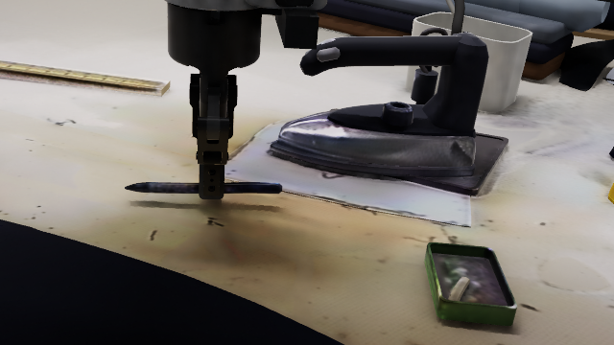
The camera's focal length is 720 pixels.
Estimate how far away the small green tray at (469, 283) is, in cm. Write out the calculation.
True size ≈ 6.1 cm
Endpoints: (428, 280), (510, 287)
Size in pixels = √((510 - 428)² + (287 - 280)²) = 82 px
Distance from the camera = focal length × true size / size in pixels = 720 × 6.1 / 82 = 53.6 cm
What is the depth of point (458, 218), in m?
0.67
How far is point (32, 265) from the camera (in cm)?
53.5
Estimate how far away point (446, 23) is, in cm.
105.1
